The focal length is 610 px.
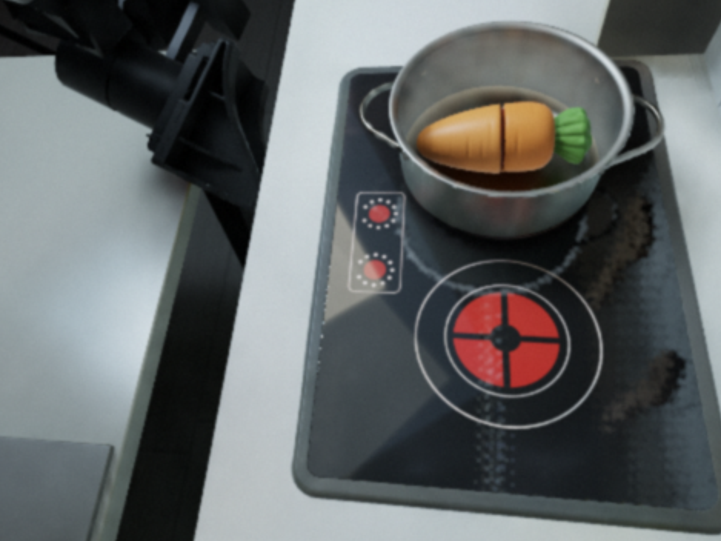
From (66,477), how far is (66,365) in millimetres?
89

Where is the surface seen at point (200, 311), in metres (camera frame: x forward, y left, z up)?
(0.969, 0.258, -0.065)

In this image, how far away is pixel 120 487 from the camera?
0.43 metres

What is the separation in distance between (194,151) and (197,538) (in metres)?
0.26

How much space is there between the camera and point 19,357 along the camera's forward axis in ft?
1.55

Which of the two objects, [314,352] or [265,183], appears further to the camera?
[265,183]

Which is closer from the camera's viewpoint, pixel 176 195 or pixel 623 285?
pixel 623 285

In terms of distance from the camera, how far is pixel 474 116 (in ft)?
1.11

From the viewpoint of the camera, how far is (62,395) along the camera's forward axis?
0.45 m

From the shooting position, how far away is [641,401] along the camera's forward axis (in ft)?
0.96

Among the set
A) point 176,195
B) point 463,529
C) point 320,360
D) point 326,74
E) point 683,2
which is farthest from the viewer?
point 176,195

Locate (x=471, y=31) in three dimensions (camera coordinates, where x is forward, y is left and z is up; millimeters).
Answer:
(349, -62, 135)

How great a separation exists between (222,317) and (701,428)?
771mm

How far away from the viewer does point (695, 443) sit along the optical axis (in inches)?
11.13

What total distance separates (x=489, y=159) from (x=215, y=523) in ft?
0.76

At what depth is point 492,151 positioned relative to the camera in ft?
1.09

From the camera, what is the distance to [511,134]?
33.0cm

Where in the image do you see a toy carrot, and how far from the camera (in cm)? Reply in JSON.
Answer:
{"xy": [472, 142], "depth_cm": 33.5}
